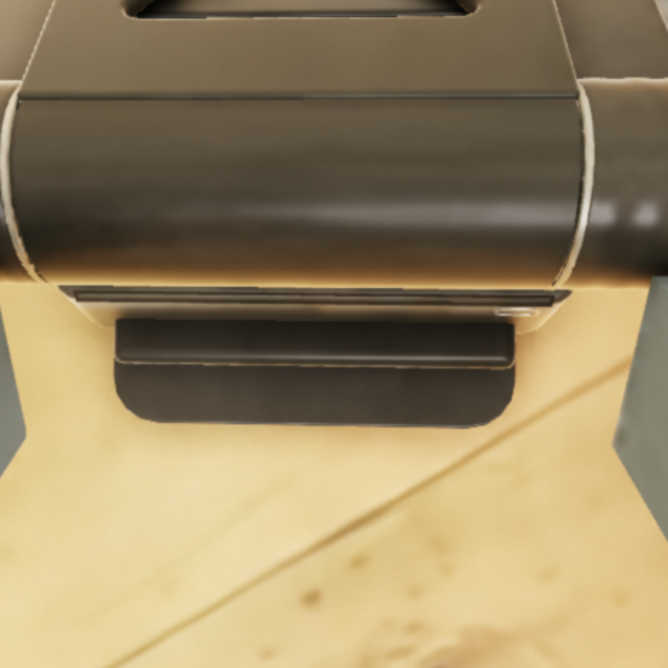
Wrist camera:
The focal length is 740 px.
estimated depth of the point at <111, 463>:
15 centimetres
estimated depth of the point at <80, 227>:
7 centimetres
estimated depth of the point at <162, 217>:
7 centimetres
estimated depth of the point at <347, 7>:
9 centimetres
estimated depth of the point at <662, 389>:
7 centimetres
